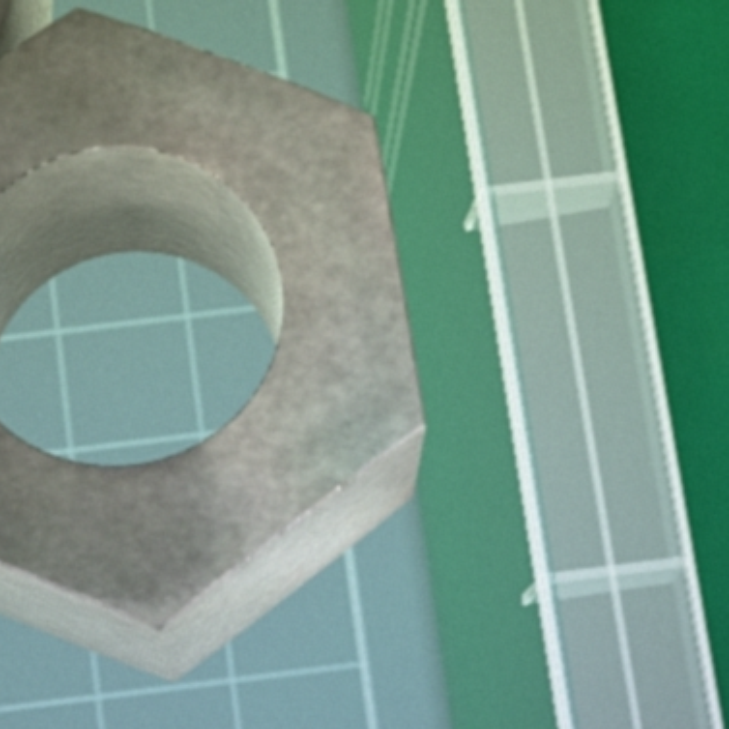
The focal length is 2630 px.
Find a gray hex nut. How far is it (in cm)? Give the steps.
Position in the image: (320, 418)
Edge pixels: (83, 10), (162, 676)
Apparent size = sqrt((162 - 83)^2 + (676 - 10)^2) = 671 px
Physical size: about 10.4 cm
Depth = focal length * physical size / apparent size = 2630 * 10.4 / 671 = 40.8 cm
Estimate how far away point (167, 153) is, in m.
0.401
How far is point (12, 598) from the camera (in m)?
0.410
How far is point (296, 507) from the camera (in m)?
0.385
